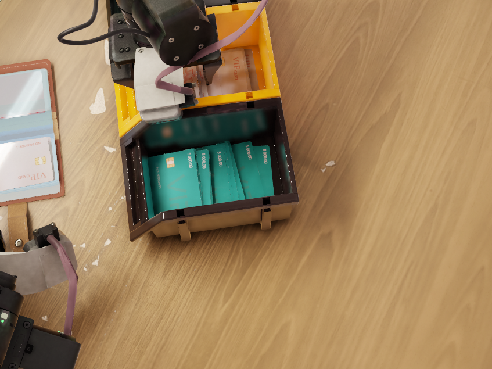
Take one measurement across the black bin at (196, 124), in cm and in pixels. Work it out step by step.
Actual size ≈ 18.4 cm
Opposite edges: (124, 183), (291, 159)
Size in the image = √((291 - 124)² + (183 - 159)²) = 169 px
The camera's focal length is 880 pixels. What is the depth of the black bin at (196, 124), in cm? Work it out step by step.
Distance from the camera = focal length · actual size / size in the image = 880 · 18.4 / 169 = 95.8 cm
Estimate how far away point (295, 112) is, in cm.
103.0
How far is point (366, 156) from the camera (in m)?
1.013
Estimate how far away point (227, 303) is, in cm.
94.3
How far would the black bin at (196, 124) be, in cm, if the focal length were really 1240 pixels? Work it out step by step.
Distance from the camera = focal length · actual size / size in the image = 1240 · 18.4 / 169 = 135.0 cm
